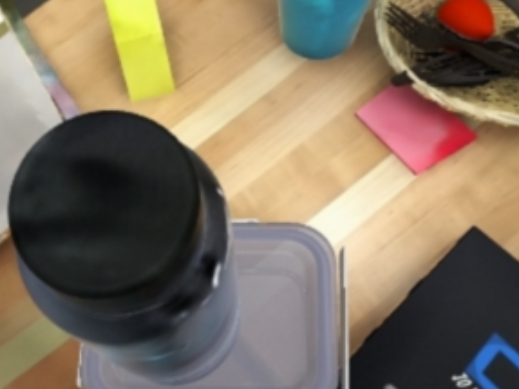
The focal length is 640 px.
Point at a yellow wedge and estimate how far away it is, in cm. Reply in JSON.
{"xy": [141, 37], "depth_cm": 50.3}
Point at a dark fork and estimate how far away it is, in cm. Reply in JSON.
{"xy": [425, 33], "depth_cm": 47.4}
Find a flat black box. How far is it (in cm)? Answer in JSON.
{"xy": [438, 375], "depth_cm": 39.3}
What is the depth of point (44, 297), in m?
0.235
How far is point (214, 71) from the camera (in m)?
0.536
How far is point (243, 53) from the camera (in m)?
0.538
